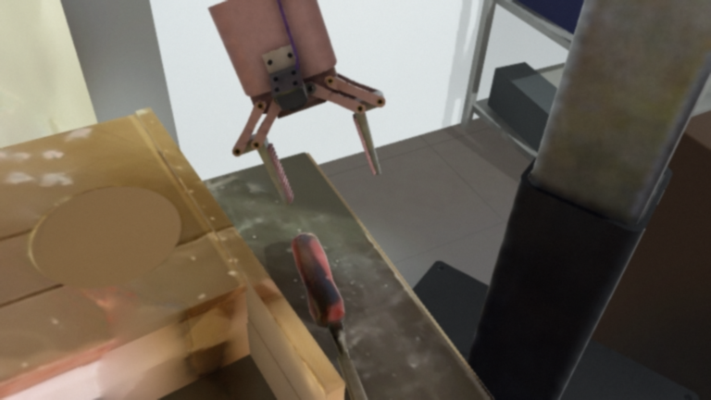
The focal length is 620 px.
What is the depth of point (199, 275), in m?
0.51
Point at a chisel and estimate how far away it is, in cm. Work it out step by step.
Pixel: (331, 301)
Endpoints: (314, 322), (344, 313)
Span in pixels = √((344 − 314)² + (322 − 313)²) = 31 px
Physical span ≈ 3.0 cm
Depth = focal length × physical span / span in pixels = 620 × 3.0 / 31 = 60.0 cm
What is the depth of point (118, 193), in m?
0.58
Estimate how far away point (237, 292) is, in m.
0.51
